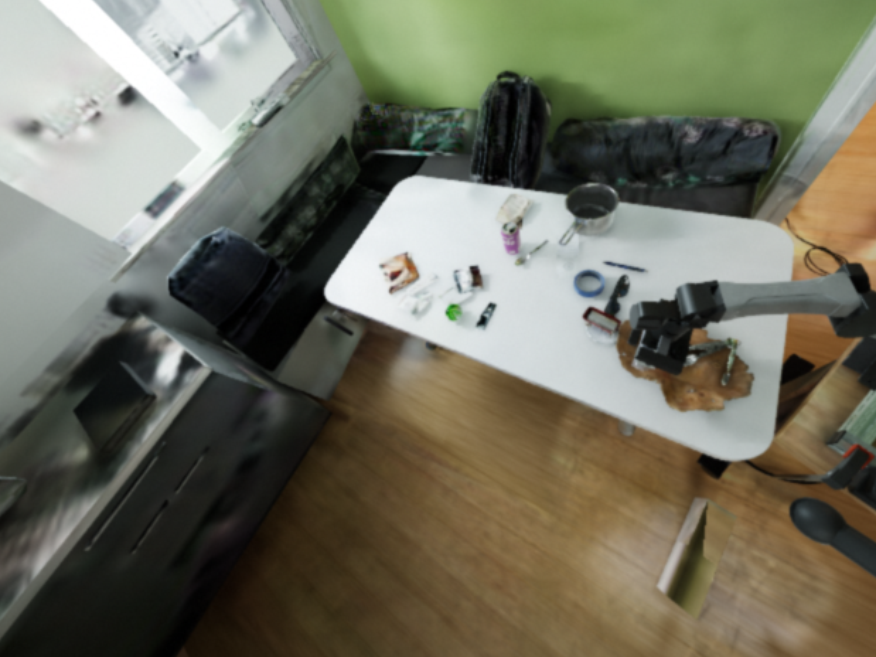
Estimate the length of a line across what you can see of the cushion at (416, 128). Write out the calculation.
Physical size ≈ 27.7 cm
Edge pixels: (415, 154), (417, 106)
Size in the image = √((417 - 415)² + (154 - 106)²) = 48 px
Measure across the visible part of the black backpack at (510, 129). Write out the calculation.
Physical size ≈ 34.1 cm
Edge pixels: (477, 124), (548, 135)
Size in the image = √((548 - 477)² + (135 - 124)²) = 72 px
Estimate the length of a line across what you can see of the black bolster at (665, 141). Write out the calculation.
Physical size ≈ 28.1 cm
Edge pixels: (665, 116), (665, 185)
Size in the image = 185 - 116 = 69 px
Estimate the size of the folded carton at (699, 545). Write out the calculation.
Physical size ≈ 35.5 cm
Edge pixels: (676, 604), (716, 504)
Size in the image = √((716 - 676)² + (604 - 504)²) = 108 px
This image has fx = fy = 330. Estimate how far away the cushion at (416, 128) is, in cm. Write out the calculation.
Depth = focal length × physical size / size in the image = 330 × 27.7 / 48 = 190.4 cm
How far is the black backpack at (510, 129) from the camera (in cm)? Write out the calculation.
Depth = focal length × physical size / size in the image = 330 × 34.1 / 72 = 156.3 cm
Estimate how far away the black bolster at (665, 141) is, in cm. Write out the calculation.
Depth = focal length × physical size / size in the image = 330 × 28.1 / 69 = 134.4 cm
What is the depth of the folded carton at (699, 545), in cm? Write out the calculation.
Depth = focal length × physical size / size in the image = 330 × 35.5 / 108 = 108.5 cm
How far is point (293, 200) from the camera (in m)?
1.842
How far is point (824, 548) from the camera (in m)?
1.147
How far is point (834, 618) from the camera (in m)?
1.068
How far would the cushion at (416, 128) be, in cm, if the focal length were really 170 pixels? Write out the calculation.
Depth = focal length × physical size / size in the image = 170 × 27.7 / 48 = 98.1 cm
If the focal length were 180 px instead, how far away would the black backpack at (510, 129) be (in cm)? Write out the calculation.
Depth = focal length × physical size / size in the image = 180 × 34.1 / 72 = 85.2 cm
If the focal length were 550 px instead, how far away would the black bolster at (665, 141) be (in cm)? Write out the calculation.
Depth = focal length × physical size / size in the image = 550 × 28.1 / 69 = 224.0 cm
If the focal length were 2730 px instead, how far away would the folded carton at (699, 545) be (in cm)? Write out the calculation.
Depth = focal length × physical size / size in the image = 2730 × 35.5 / 108 = 897.4 cm
